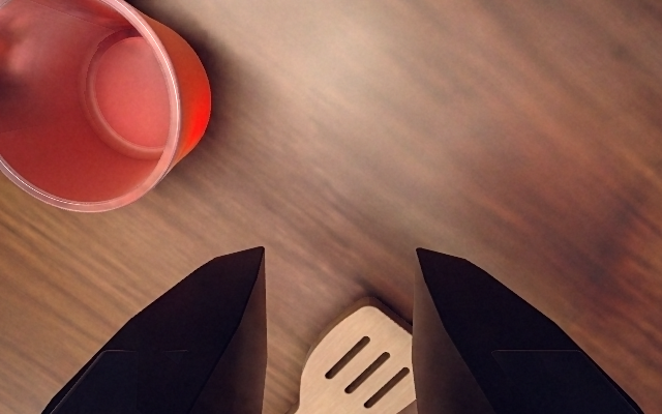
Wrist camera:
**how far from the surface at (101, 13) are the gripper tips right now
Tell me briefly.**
Something like 4.2 in.

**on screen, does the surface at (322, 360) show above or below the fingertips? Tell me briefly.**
The surface at (322, 360) appears below the fingertips in the image.

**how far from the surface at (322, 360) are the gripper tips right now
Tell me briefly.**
Something like 3.5 in.

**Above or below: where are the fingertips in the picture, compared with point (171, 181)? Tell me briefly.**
In the picture, the fingertips are below point (171, 181).

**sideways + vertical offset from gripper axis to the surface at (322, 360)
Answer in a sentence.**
The gripper should go 0.2 in left and 2.3 in down.

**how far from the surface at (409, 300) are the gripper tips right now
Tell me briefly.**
Something like 3.4 in.

